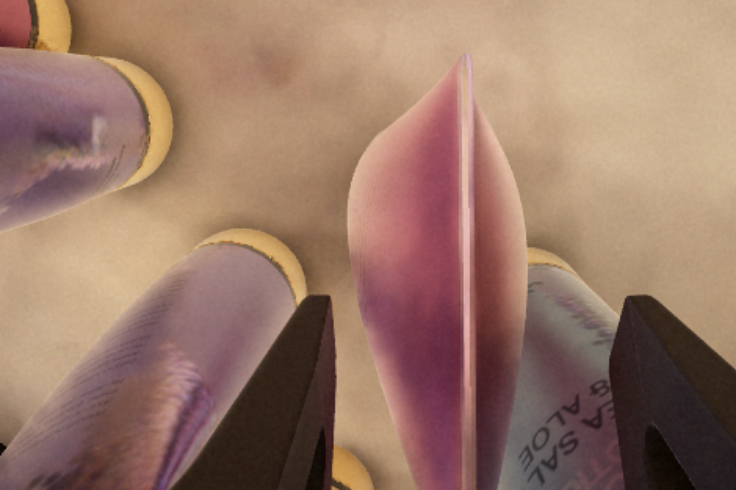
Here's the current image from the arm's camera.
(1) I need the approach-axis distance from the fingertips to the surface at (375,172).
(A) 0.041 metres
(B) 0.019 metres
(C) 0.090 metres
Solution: (A) 0.041 metres
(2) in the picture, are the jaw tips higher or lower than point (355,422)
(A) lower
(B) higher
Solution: (B) higher
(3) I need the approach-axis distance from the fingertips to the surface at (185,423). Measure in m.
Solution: 0.011 metres
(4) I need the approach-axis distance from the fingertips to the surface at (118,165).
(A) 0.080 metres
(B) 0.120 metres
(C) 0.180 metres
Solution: (B) 0.120 metres
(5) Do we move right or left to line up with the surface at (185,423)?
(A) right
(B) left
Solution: (B) left
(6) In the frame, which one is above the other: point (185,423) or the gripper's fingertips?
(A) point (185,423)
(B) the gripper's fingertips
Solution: (B) the gripper's fingertips
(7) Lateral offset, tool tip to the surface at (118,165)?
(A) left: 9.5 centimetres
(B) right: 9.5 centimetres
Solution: (A) left: 9.5 centimetres
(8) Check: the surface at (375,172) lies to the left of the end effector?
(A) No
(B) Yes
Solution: (B) Yes
